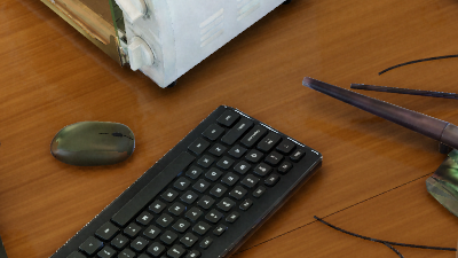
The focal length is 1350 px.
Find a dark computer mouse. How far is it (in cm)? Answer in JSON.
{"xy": [86, 143], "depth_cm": 146.2}
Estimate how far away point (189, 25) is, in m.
1.448
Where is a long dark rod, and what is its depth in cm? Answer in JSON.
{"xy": [405, 120], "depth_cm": 138.8}
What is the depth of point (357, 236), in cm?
135.1
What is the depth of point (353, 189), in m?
1.390
